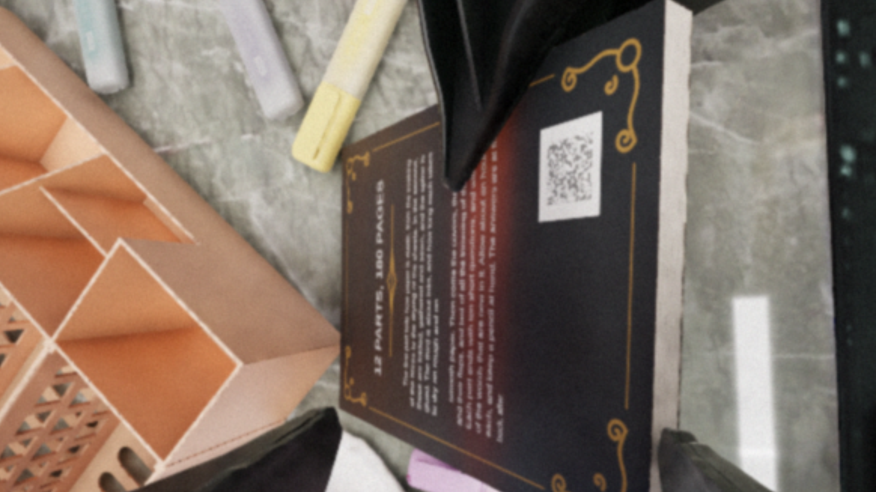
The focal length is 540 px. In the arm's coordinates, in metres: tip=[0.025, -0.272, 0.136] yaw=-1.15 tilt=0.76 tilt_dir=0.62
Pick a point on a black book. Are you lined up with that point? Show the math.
Black book: pixel (520, 324)
Spot straight below the gripper: (525, 376)
Offset right in the image ≈ -0.003 m
Offset up in the image ≈ 0.017 m
Image right, in the arm's axes = (cos(yaw), sin(yaw)) = (cos(-1.15), sin(-1.15)) = (0.408, -0.913)
Image up, in the arm's axes = (-sin(yaw), cos(yaw)) = (0.913, 0.408)
Move = offset right × image right + offset up × image up = -0.003 × (0.408, -0.913) + 0.017 × (0.913, 0.408) = (0.014, 0.010) m
Goal = tip + move = (0.025, -0.272) + (0.014, 0.010) = (0.039, -0.262) m
Length of the move = √(0.014² + 0.010²) = 0.017 m
Lined up (within 0.02 m)? 0.017 < 0.02, so yes
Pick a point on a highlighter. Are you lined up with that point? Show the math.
Highlighter: pixel (247, 33)
Spot straight below the gripper: (525, 376)
Offset right in the image ≈ -0.182 m
Offset up in the image ≈ 0.164 m
Image right, in the arm's axes = (cos(yaw), sin(yaw)) = (cos(-1.15), sin(-1.15)) = (0.408, -0.913)
Image up, in the arm's axes = (-sin(yaw), cos(yaw)) = (0.913, 0.408)
Move = offset right × image right + offset up × image up = -0.182 × (0.408, -0.913) + 0.164 × (0.913, 0.408) = (0.075, 0.233) m
Goal = tip + move = (0.025, -0.272) + (0.075, 0.233) = (0.100, -0.039) m
Length of the move = √(0.075² + 0.233²) = 0.245 m
Lined up (within 0.02 m)? 0.245 ≥ 0.02, so no
